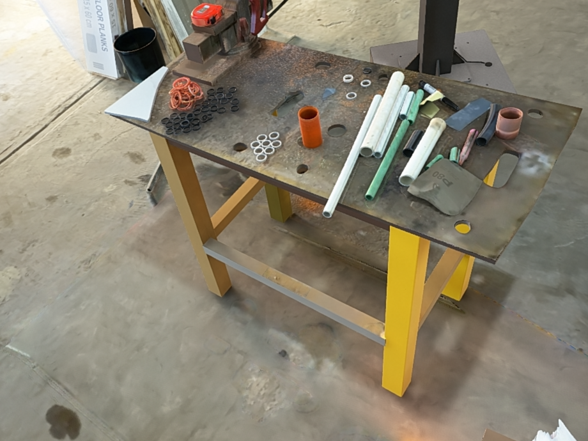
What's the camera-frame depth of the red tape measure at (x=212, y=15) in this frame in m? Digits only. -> 1.5
